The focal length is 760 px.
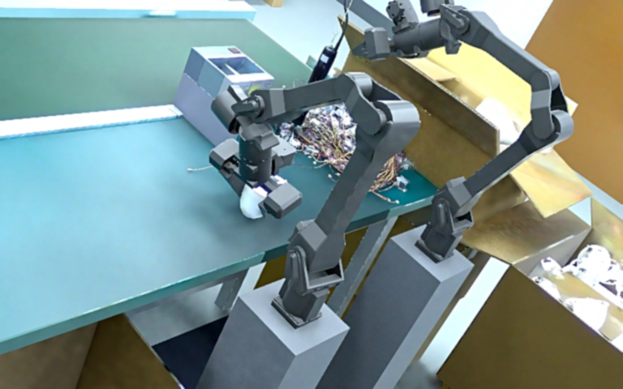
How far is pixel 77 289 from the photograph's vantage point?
3.607 ft

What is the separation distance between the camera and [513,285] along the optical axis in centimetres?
173.7

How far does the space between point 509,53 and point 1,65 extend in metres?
0.982

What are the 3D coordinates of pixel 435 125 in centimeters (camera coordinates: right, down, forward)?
(29.4, -16.5, 180.4)

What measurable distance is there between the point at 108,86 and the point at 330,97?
67.0 centimetres

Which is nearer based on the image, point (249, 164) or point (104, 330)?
point (249, 164)

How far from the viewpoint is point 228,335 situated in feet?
4.140

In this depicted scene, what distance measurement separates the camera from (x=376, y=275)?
1.599 m

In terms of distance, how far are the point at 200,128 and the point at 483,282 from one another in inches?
70.14

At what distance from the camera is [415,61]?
2.102 m

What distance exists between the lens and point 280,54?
2117 millimetres

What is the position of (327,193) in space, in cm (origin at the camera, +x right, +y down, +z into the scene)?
(3.3, -0.3, 160.4)

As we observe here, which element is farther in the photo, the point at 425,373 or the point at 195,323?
the point at 425,373

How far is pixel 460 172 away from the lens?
1.793 metres

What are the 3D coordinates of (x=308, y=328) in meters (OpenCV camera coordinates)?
(-0.005, 0.218, 1.232)

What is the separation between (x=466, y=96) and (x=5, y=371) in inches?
55.05

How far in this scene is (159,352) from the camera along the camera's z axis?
2064 mm

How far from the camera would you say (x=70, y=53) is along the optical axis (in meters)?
1.654

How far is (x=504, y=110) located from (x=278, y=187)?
85.4cm

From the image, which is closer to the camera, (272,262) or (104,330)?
(104,330)

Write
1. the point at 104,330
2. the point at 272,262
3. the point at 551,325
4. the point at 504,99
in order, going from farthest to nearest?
the point at 272,262 > the point at 504,99 > the point at 551,325 > the point at 104,330

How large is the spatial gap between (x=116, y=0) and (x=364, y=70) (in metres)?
0.650

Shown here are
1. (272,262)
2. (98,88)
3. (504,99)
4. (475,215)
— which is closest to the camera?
(98,88)
